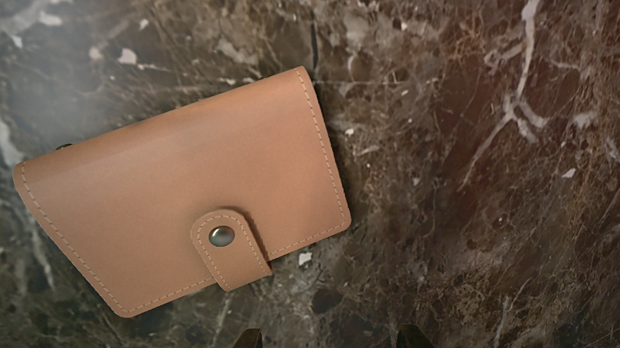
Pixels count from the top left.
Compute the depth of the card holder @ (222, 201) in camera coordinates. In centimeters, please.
12.6
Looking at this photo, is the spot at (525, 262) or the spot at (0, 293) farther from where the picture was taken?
spot at (525, 262)
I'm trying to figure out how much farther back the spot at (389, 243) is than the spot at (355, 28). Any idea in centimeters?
3.9
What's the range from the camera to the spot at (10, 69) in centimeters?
11.4
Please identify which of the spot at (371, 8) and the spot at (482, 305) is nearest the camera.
spot at (371, 8)
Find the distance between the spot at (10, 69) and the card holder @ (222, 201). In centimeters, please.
8.5
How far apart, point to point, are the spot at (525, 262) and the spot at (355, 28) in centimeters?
17.4
